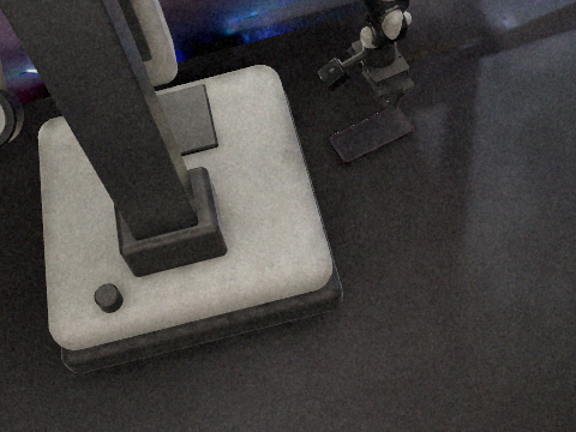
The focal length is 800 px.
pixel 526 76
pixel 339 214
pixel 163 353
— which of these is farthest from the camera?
pixel 526 76

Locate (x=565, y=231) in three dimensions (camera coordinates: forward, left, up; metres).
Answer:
(1.441, -0.494, -0.027)

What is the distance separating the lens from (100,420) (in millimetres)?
1363

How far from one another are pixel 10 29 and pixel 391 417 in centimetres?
104.8

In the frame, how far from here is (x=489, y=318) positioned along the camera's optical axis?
4.503 ft

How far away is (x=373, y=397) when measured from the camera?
132.5cm

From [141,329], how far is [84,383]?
0.687ft

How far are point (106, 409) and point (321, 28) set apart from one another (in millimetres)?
938

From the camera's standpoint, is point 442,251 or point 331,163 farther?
point 331,163

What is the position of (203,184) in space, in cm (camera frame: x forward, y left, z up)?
(125.6, 13.4, 5.0)

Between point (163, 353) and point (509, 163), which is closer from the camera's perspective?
point (163, 353)

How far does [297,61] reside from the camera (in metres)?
1.732

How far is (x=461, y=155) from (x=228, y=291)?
569mm

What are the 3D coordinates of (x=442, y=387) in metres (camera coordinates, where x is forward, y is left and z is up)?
(1.321, -0.253, -0.281)

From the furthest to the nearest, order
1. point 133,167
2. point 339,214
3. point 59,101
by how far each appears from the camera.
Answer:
point 339,214, point 133,167, point 59,101

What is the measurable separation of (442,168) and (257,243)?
45.0 centimetres

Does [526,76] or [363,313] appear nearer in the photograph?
[363,313]

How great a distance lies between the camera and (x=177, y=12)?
154.5cm

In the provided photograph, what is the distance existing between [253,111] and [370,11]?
0.299 m

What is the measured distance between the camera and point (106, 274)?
4.236ft

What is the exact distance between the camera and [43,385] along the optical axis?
1410mm

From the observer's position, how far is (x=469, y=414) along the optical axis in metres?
1.292

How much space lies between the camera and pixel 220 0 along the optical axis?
154.6cm
